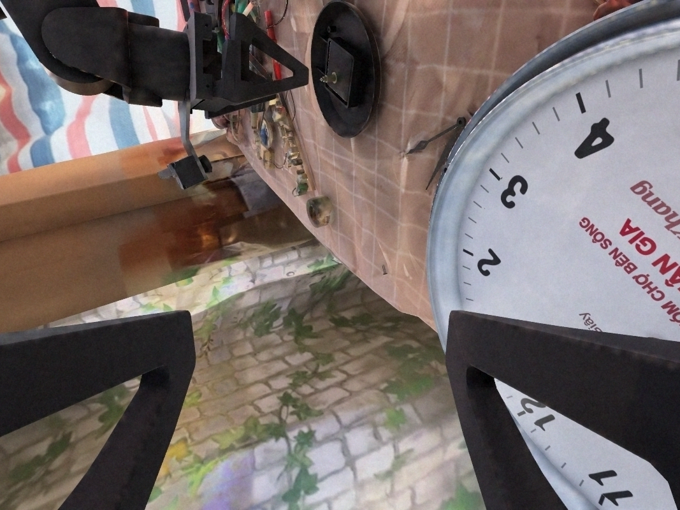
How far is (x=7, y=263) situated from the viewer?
35.46 inches

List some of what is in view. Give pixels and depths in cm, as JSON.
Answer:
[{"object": "long brown circuit board", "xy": [294, 151], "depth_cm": 58.0}, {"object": "black square clock movement", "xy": [341, 63], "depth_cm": 40.5}, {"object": "round black back cover", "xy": [350, 21], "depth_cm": 39.0}, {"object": "tape roll", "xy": [321, 218], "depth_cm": 54.7}]

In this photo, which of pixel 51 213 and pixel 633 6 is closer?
pixel 633 6

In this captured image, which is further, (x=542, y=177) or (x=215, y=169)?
(x=215, y=169)

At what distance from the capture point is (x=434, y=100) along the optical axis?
329 mm

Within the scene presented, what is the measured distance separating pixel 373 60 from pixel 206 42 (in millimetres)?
149

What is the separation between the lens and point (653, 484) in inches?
8.25

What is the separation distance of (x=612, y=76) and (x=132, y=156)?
4.050 feet

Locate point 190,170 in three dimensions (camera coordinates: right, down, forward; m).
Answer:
(-0.136, -0.077, 0.364)

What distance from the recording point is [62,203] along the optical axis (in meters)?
0.997

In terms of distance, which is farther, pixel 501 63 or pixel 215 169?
pixel 215 169

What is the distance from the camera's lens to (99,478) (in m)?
0.067

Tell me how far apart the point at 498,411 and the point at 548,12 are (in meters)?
0.246

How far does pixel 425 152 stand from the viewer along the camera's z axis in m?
0.357

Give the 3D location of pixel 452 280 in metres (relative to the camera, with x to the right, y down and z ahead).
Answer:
(0.082, 0.018, 0.295)

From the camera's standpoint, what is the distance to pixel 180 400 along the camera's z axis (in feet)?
0.284

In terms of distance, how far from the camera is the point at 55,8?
286 mm

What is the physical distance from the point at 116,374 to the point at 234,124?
78.8 centimetres
